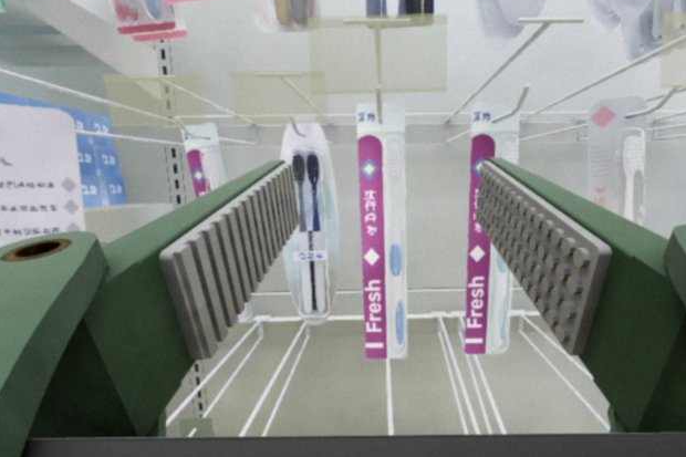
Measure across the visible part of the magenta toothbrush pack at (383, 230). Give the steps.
True span ~ 4.4 cm
Endpoints: (359, 231), (407, 230)
Span in pixels = sqrt((407 - 359)**2 + (231 - 230)**2) = 48 px
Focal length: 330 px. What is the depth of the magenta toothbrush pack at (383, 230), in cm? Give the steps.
Depth = focal length * true span / span in pixels = 330 * 4.4 / 48 = 30.3 cm
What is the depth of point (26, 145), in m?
0.26
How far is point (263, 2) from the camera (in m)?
0.29
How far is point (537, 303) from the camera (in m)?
0.07
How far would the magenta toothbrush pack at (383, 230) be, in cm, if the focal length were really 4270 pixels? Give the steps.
Depth = focal length * true span / span in pixels = 4270 * 4.4 / 48 = 391.4 cm
